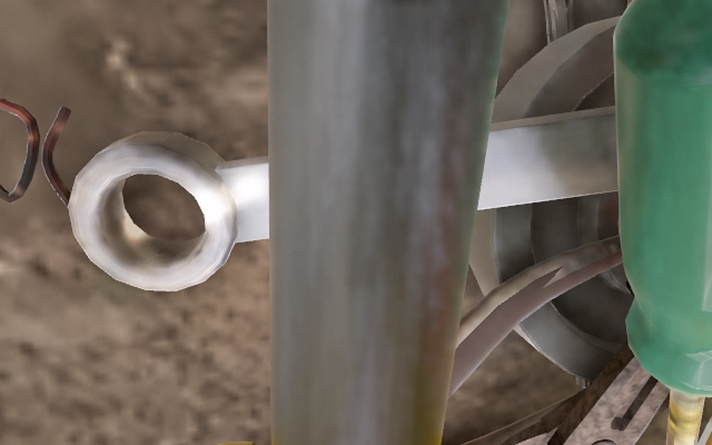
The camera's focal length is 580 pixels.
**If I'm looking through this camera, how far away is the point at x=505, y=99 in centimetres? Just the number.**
18.3

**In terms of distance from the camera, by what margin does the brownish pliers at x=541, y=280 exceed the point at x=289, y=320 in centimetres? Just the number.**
9.7

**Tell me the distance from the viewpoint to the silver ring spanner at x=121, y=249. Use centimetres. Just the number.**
15.8

